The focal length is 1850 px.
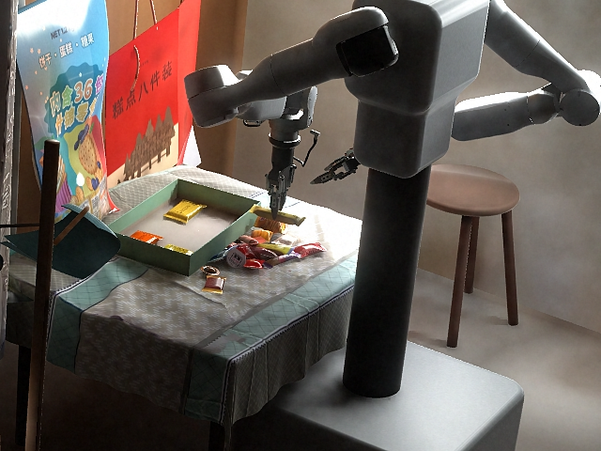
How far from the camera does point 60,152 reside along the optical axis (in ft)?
13.246

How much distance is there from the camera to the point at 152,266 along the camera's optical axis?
4.064m

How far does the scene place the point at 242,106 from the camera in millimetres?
3780

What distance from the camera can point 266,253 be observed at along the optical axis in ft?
13.604

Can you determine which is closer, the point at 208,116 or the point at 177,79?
the point at 208,116

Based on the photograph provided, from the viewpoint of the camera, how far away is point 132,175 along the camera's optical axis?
447.5 centimetres

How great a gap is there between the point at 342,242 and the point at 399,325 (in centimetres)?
35.7

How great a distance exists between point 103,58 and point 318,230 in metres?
0.644

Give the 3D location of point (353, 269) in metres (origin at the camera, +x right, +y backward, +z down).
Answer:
(0.119, -4.161, 0.098)

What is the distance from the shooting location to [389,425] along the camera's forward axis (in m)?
3.955

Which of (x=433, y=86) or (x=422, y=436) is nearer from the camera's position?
(x=433, y=86)

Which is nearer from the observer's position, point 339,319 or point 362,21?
point 362,21

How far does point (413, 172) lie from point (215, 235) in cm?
64.0

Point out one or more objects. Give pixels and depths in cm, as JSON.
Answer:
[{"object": "white lid jelly cup", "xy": [237, 259], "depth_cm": 410.9}, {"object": "stool", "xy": [451, 196], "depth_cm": 477.3}, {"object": "red floral packet", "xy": [305, 251], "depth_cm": 418.8}, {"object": "yellow wavy biscuit packet", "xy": [184, 209], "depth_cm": 432.1}]

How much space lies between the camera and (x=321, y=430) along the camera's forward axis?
3.922 metres

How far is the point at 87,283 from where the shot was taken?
13.059 feet

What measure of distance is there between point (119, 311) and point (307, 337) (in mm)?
414

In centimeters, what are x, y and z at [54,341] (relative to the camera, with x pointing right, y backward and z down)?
(-52.2, -394.1, 24.7)
